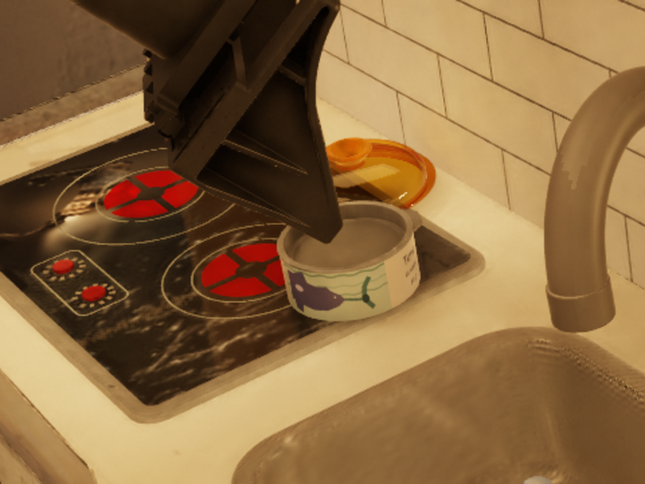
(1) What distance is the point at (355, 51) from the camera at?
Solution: about 112.7 cm
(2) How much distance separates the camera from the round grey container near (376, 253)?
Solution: about 97.5 cm
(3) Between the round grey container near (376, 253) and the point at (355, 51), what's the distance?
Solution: about 18.8 cm
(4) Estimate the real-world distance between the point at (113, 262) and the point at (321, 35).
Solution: about 26.1 cm
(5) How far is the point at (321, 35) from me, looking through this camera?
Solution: about 83.3 cm
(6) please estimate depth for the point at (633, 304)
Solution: about 94.5 cm
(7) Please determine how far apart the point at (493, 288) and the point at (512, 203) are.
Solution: about 7.3 cm
